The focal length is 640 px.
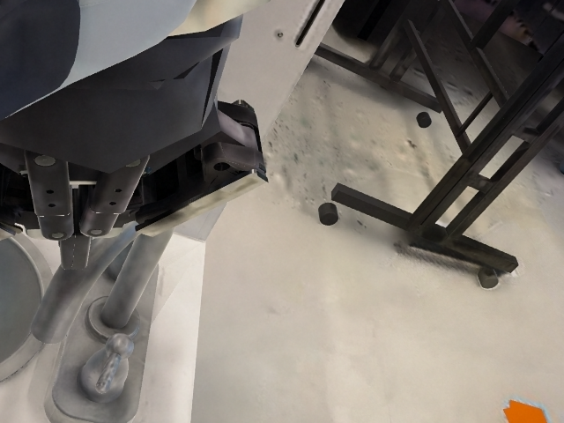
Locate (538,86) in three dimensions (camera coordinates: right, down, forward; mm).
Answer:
(487, -237, 1206)

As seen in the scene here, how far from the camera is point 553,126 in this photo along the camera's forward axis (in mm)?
1274

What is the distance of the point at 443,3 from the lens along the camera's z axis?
1660mm

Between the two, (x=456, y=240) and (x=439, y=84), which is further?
(x=439, y=84)

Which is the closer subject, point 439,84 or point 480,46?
point 480,46

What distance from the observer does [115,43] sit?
0.352 feet

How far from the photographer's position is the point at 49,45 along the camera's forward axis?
9.4 cm

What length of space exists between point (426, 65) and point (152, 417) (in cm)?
141.5

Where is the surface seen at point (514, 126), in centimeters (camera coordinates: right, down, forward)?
(46.7, -17.1, 127.8)

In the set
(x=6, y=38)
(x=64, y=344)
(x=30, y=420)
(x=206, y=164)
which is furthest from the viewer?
(x=64, y=344)

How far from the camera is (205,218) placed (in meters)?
0.558

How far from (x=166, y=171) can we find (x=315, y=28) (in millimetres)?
223

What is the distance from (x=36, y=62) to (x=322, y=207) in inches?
53.60

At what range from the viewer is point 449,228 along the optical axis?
1.475m

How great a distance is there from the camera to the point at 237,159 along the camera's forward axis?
8.72 inches

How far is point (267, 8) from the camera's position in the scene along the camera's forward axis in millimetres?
428

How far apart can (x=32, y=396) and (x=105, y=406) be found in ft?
0.155
